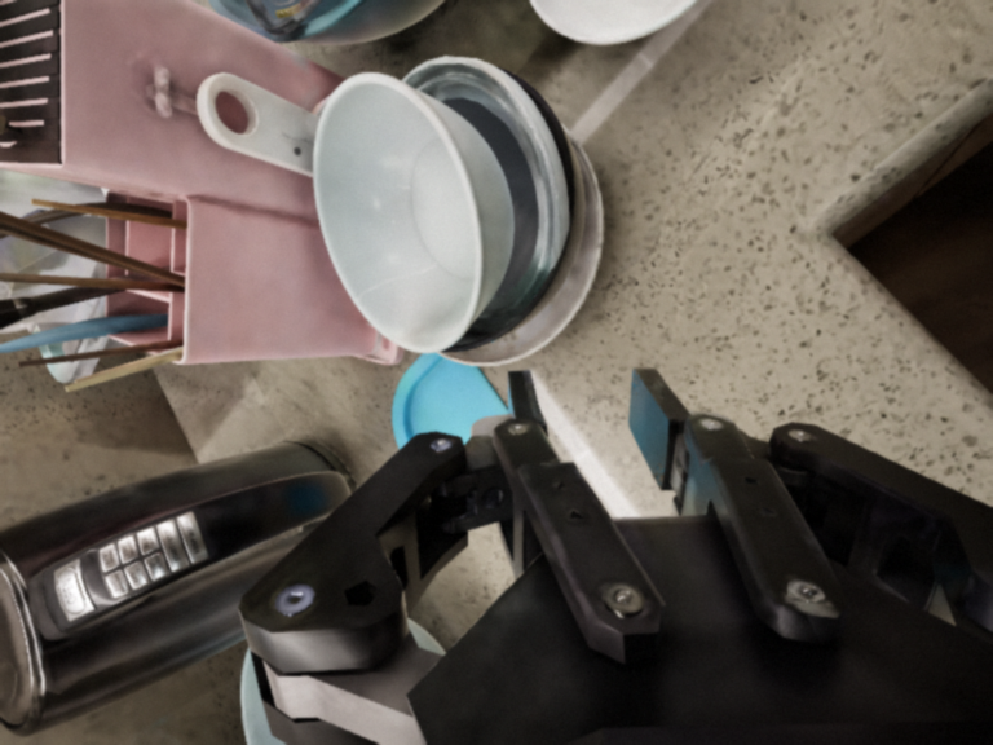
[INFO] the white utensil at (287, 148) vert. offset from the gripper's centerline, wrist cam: Up: 75 millimetres
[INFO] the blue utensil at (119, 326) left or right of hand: Left
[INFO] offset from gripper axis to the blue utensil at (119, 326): Left: 274 millimetres, down: 36 millimetres
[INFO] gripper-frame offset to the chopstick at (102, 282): Left: 243 millimetres, up: 5 millimetres, forward: 146 millimetres
